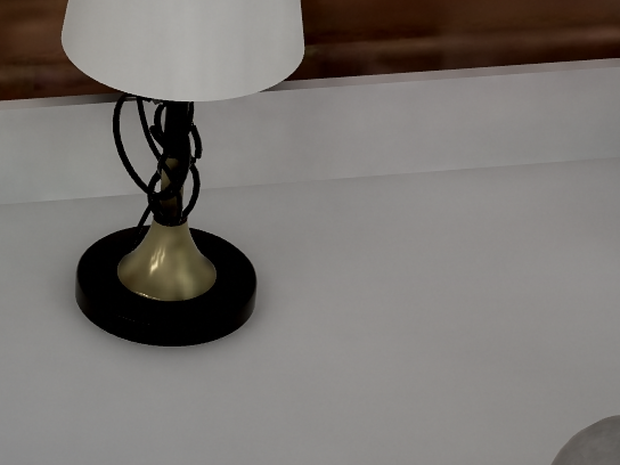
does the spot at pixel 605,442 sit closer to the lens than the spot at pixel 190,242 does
Yep
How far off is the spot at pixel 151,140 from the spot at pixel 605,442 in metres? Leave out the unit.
0.85
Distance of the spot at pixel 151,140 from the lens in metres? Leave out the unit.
2.41
